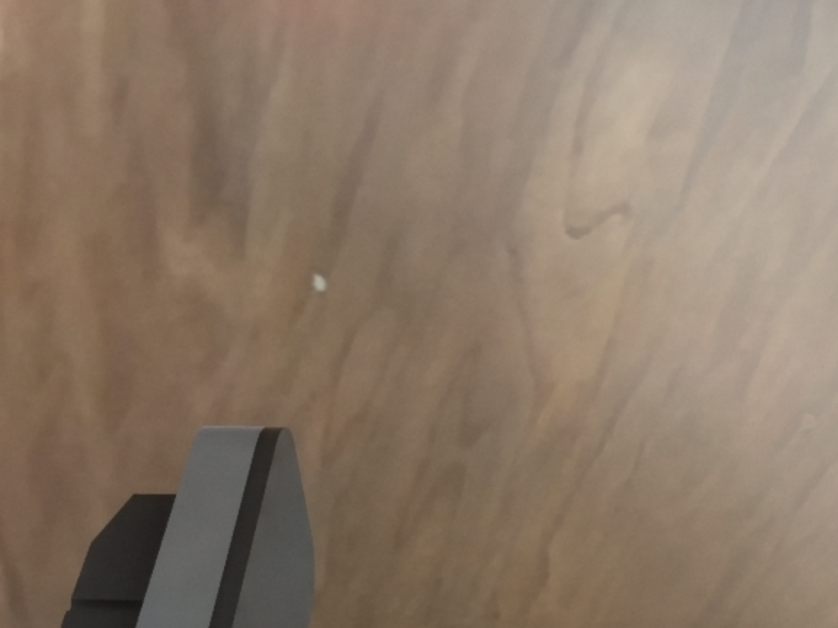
How far forward of the tool tip is the spot at x=160, y=340, along the tool axis? In cm, please. 27.1 cm.
Is the spot at x=160, y=340 right of the gripper or left of it? Left.
How far is the spot at x=421, y=288 from my fingertips? In cm, please. 33.7 cm.
